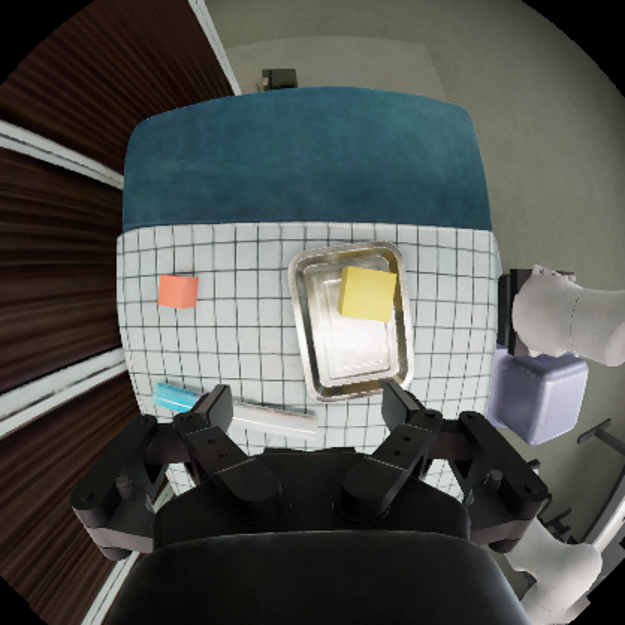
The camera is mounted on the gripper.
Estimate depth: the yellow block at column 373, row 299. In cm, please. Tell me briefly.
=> Estimated at 36.3 centimetres.
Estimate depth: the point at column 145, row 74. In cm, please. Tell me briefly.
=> Estimated at 43.2 centimetres.
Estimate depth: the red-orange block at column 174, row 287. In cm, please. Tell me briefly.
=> Estimated at 38.5 centimetres.
